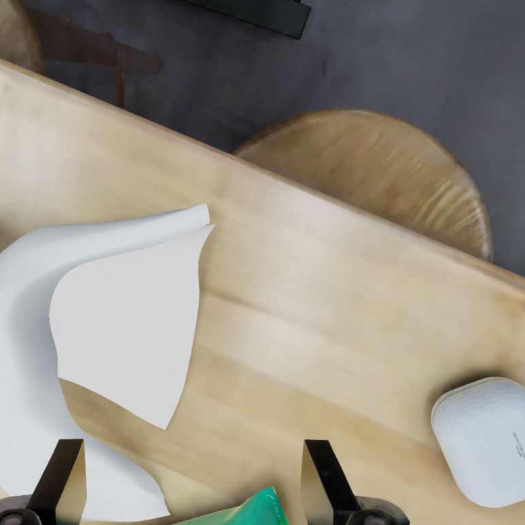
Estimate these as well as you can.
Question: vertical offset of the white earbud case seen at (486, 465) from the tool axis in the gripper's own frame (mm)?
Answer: The gripper's vertical error to the white earbud case seen at (486, 465), expressed in its own frame, is 48 millimetres down.

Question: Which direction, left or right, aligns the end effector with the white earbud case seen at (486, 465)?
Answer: In this image, the white earbud case seen at (486, 465) sits on the gripper's right.

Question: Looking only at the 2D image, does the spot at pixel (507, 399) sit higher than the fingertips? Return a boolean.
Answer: True.

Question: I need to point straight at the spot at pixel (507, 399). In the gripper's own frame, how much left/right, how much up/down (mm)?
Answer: The in-plane displacement from the gripper axis to the spot at pixel (507, 399) amounts to 150 millimetres to the right and 15 millimetres down.

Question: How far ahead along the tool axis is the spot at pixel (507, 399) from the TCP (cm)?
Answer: The gripper's remaining advance to be level with the spot at pixel (507, 399) is 8.0 centimetres.

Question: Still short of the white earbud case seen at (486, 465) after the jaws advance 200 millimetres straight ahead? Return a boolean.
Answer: false

